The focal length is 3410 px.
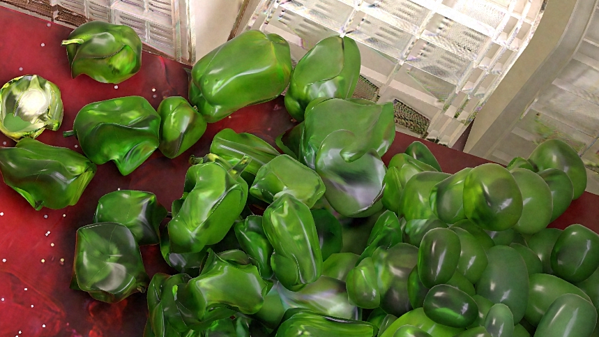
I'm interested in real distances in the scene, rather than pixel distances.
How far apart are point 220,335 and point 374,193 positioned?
0.790 ft

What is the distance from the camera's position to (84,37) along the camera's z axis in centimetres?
392.3

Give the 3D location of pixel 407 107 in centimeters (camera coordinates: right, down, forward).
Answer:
(12.8, -7.2, 404.2)

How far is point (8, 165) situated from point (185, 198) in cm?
24.0

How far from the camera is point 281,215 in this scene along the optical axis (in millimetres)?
3709

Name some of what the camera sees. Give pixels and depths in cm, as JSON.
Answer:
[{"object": "wide green pepper", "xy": [113, 137], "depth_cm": 386.4}]

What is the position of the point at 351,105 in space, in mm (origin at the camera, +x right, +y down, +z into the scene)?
(59, -71, 3862)

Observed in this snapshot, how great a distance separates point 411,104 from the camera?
403.1cm

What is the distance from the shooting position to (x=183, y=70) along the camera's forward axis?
3.961 metres

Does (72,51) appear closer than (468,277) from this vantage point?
No

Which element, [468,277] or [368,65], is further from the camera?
[368,65]

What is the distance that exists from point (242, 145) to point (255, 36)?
0.136 m

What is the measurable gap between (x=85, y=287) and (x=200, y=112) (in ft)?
0.851

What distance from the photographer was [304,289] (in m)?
3.740

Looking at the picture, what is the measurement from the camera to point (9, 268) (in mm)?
3864

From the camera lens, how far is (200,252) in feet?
12.511

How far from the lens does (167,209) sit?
3.891m
